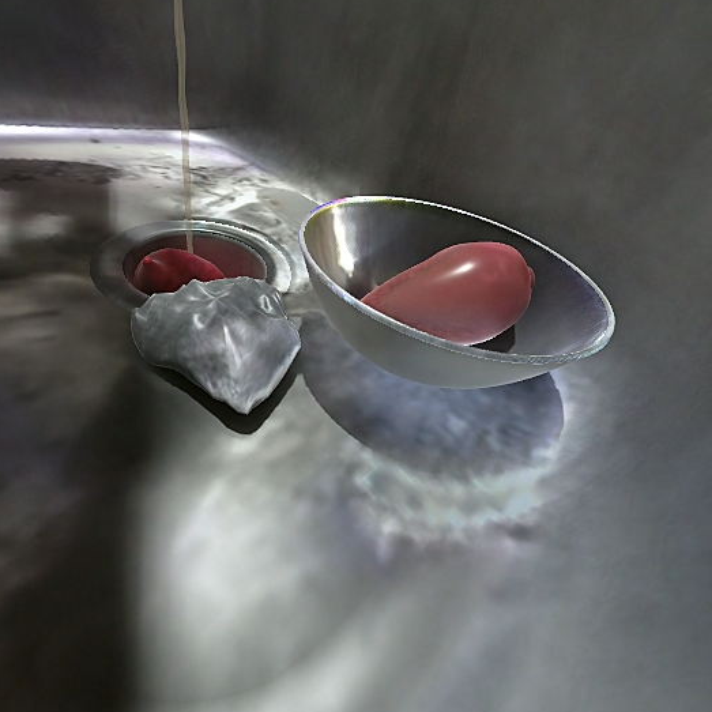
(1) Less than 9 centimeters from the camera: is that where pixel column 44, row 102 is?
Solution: nope
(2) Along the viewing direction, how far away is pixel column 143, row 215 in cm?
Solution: 20.1 centimeters or so.
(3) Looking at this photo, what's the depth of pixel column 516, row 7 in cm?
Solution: Approximately 18.1 centimeters.
